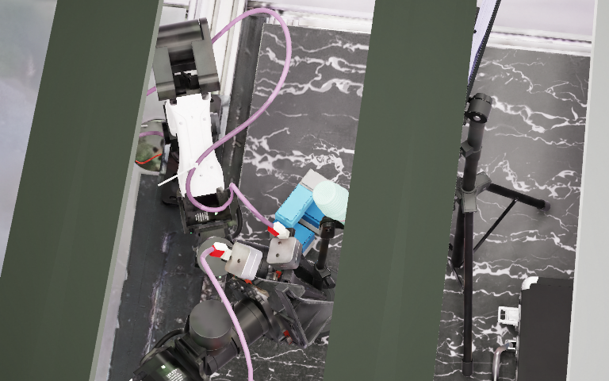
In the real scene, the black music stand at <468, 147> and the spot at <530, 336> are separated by 0.41 meters, point to point.
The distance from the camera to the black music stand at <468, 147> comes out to 3.26 meters.
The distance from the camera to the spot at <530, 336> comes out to 3.53 meters.
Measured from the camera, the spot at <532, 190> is 3.71 meters away.
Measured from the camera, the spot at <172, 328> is 3.62 meters away.
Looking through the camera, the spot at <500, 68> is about 3.81 meters away.
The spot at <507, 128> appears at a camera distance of 3.76 meters.
